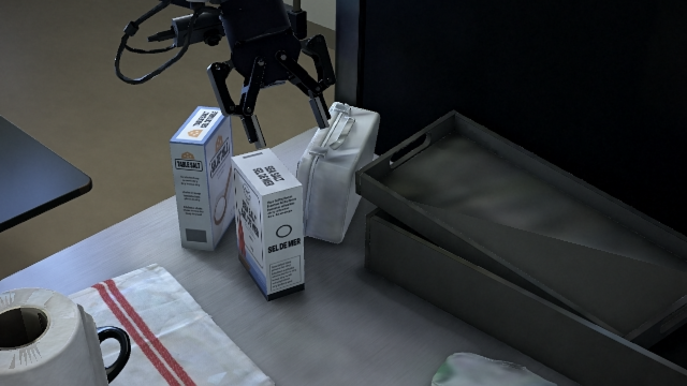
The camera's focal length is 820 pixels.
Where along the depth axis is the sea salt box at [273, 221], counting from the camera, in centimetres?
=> 96.9 cm
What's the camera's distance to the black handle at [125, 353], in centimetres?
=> 79.5 cm
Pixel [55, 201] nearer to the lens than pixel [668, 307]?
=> nope
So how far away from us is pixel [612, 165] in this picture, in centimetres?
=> 107.2 cm
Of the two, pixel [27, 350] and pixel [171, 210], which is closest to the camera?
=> pixel [27, 350]
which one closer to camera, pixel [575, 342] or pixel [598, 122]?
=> pixel [575, 342]
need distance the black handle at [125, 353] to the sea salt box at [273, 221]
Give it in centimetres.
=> 24.8 cm
